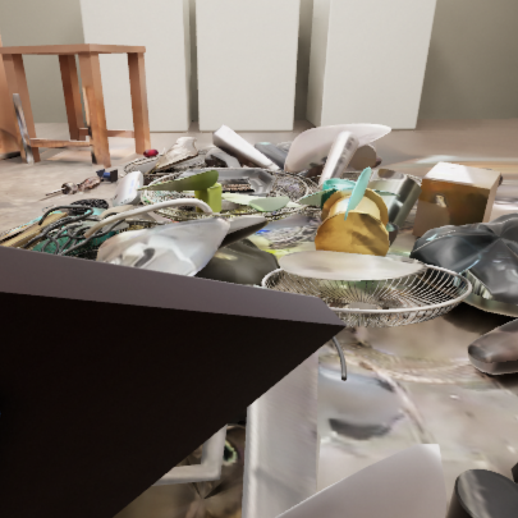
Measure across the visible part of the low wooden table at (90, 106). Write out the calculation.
Real size ≈ 56.1 cm
Endpoints: (12, 109), (148, 104)
Size in pixels = √((148 - 12)² + (109 - 104)²) = 136 px
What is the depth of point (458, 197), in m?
0.946
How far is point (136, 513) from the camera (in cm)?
35.7
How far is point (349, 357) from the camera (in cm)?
63.2
